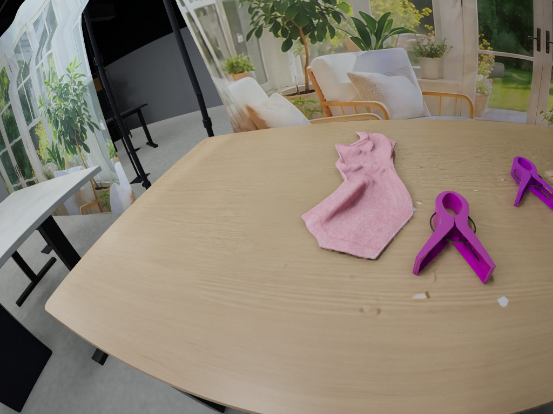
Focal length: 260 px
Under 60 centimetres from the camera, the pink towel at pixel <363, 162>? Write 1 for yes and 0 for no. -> 1
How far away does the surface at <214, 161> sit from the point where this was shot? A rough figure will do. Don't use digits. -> Sixty-five centimetres.
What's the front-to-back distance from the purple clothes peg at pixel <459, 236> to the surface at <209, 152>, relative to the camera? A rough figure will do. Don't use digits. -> Forty-five centimetres.
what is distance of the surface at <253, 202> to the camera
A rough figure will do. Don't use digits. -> Forty-five centimetres.
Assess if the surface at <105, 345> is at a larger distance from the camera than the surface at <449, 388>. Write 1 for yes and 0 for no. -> 1
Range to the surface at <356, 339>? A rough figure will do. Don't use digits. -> Twenty-two centimetres.
